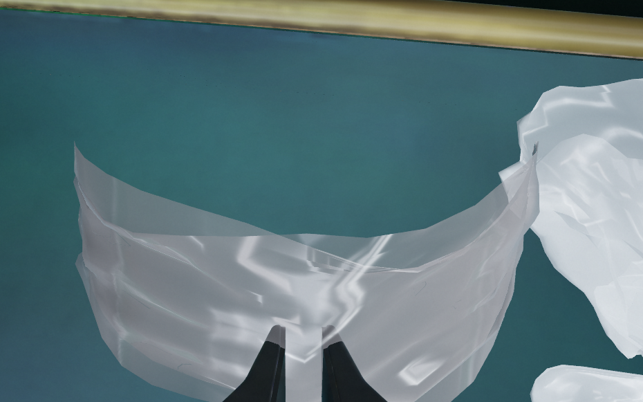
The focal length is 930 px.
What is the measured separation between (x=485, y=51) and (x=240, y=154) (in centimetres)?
8.1

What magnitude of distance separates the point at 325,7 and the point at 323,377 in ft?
0.400

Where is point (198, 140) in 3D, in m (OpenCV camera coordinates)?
(-0.038, -0.019, 0.289)

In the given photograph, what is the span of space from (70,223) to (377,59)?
0.113 meters

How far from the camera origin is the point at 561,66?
0.281 metres

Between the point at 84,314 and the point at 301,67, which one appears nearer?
the point at 301,67

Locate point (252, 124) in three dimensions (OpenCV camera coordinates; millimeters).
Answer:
(-21, -23, 287)

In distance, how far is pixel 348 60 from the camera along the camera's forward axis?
0.278 meters

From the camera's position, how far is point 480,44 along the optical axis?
0.279 m

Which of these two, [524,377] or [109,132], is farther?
[524,377]

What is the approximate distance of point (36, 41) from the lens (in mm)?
271

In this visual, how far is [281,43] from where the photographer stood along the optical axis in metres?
0.274

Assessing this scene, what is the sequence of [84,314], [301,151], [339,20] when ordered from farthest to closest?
[84,314], [301,151], [339,20]

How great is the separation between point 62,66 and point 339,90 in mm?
83

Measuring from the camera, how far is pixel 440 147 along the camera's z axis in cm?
29.3

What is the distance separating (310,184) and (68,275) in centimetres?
8.9

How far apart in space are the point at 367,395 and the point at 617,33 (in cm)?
15.7

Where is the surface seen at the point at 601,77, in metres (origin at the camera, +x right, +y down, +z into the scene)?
(0.085, -0.037, 0.283)

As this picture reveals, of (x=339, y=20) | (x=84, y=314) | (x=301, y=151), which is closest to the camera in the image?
(x=339, y=20)

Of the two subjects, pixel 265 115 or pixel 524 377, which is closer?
pixel 265 115

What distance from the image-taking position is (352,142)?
291mm

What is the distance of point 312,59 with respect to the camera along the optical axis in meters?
0.277

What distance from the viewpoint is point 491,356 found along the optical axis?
33.4cm
